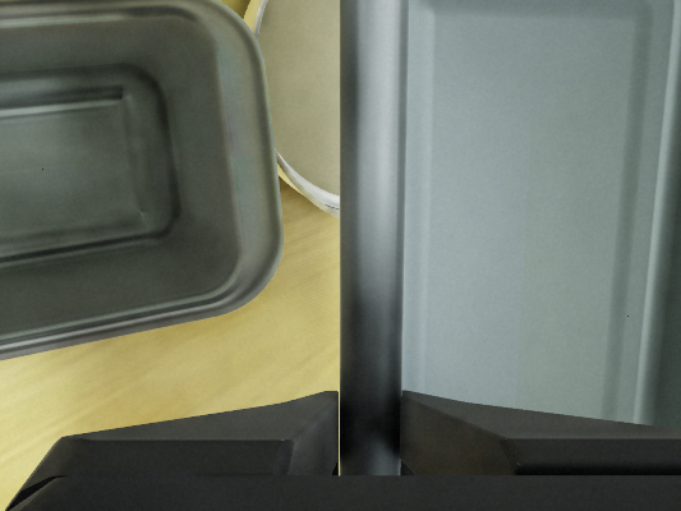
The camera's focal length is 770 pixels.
Input: which of the point at (332,56) and the point at (107,21) does the camera see from farther away
Answer in a sentence.
Output: I think the point at (332,56).
Input: Say how much deeper the point at (125,219) sits than the point at (433,205). Tell me briefly.
Output: 185 mm more distance.
Input: What's the range from the camera to the point at (593,372)? Tell me briefly.
Output: Maybe 196 mm.
Input: What's the depth of the point at (489,146) in this frame? Tell me briefly.
Output: Estimated at 171 mm.
Input: Compute the depth of the point at (665,328) in camera coordinates. Tell me briefly.
Output: About 198 mm.
Input: how far is it the point at (433,205) to the point at (332,56)
Tell me briefly.
Output: About 223 mm apart.
